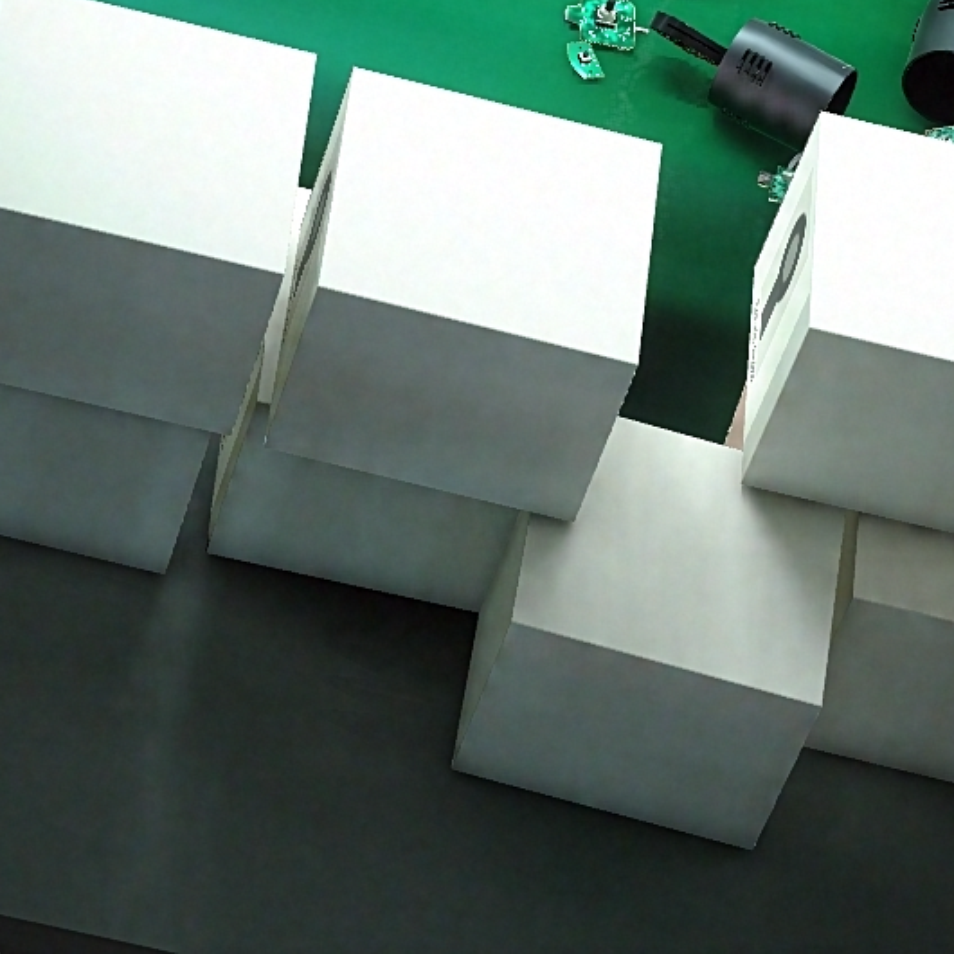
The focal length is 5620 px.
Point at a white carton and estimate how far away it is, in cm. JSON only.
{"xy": [186, 153], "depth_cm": 266.3}
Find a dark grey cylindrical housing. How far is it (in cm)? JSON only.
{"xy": [753, 89], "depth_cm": 309.7}
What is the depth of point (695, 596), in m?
2.728
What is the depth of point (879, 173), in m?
2.780
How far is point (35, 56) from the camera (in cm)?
267.8
